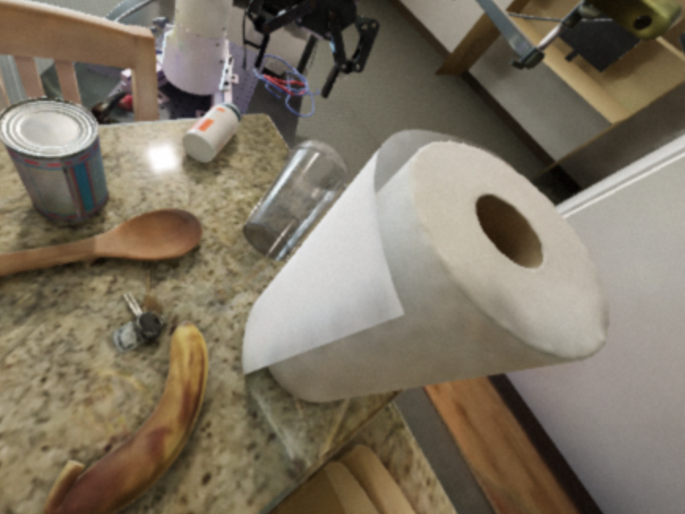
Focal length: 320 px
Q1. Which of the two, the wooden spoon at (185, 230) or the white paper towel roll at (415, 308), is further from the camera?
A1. The wooden spoon

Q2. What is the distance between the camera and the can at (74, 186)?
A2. 0.277 meters

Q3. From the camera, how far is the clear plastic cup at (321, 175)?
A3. 0.412 meters

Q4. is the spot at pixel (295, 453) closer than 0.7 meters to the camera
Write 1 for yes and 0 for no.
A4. 1

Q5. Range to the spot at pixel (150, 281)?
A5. 0.337 meters

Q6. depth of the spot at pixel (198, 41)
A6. 0.592 meters

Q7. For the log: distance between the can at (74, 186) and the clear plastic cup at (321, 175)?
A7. 0.274 meters

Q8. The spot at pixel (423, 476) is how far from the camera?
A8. 0.537 meters

